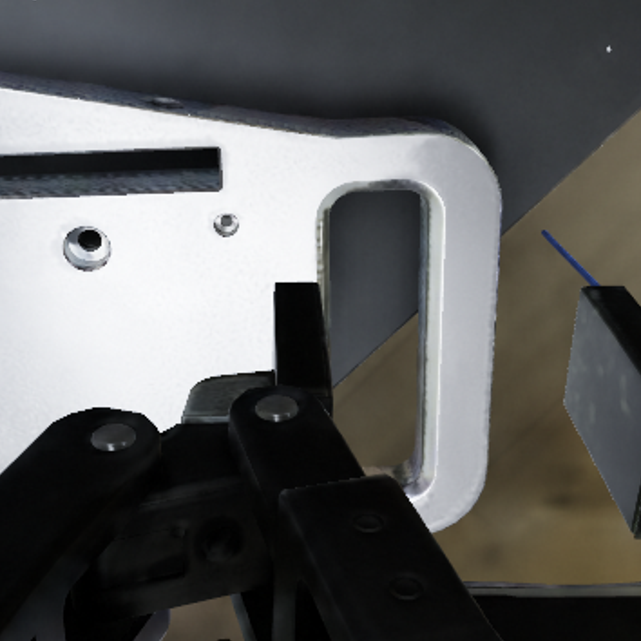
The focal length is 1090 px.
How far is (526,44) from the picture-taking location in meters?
0.30

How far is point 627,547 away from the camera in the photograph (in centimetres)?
131.2

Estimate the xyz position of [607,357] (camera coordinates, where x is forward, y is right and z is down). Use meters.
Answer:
(0.156, 0.041, 0.005)

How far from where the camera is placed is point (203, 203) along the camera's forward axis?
11.32 inches

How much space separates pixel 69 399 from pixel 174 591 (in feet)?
0.63

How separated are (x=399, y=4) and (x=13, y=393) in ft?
0.50

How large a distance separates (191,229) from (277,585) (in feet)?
0.62

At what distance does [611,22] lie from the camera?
0.30 meters

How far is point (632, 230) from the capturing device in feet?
3.76

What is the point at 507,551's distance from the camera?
4.269 feet

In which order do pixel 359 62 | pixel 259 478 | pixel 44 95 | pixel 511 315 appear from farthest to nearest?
pixel 511 315 > pixel 359 62 > pixel 44 95 > pixel 259 478

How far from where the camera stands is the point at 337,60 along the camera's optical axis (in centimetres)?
29.6

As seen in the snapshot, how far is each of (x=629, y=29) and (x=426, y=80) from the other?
0.185ft

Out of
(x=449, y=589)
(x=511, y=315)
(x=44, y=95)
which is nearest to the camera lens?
(x=449, y=589)

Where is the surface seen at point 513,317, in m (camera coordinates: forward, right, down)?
(1.176, 0.207, -0.003)

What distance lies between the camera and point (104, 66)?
29.1 centimetres

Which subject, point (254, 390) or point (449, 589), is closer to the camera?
point (449, 589)

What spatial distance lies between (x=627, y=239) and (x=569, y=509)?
1.100 ft

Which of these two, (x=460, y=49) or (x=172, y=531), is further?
(x=460, y=49)

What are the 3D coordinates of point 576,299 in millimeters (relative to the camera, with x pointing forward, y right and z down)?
(1173, 274, -22)

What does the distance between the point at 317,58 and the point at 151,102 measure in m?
0.05

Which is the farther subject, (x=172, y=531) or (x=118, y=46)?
(x=118, y=46)

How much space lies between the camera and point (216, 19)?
28.9cm
